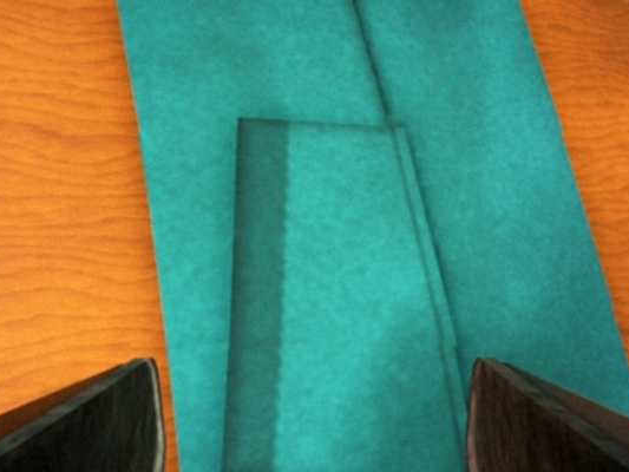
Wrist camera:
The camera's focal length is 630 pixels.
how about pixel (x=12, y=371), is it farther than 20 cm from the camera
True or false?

False.

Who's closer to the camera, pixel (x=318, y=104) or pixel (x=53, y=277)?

Pixel (x=53, y=277) is the nearer one.

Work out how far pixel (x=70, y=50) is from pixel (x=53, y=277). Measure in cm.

My estimate is 7.6 cm.

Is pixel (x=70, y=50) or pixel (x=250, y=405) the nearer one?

Pixel (x=250, y=405) is the nearer one.

